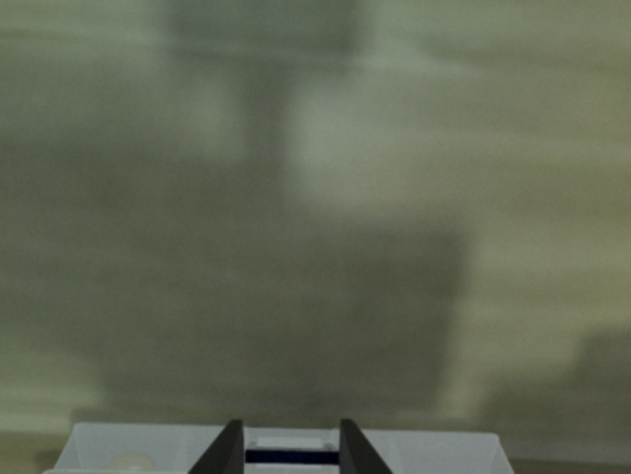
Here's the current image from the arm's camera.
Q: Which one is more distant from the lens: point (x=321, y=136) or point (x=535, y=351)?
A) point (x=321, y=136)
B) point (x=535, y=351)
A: B
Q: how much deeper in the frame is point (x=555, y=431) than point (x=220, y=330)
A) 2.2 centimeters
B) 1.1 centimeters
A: A
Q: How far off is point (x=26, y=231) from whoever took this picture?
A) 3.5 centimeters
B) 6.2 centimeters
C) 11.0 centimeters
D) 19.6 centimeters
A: C
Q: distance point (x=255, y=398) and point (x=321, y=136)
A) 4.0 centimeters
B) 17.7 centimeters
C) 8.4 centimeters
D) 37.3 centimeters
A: C
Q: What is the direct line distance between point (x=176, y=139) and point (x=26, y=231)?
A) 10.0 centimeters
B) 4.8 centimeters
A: B
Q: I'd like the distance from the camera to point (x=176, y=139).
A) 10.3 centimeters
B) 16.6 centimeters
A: A
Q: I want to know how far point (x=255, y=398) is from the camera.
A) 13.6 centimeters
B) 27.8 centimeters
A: A
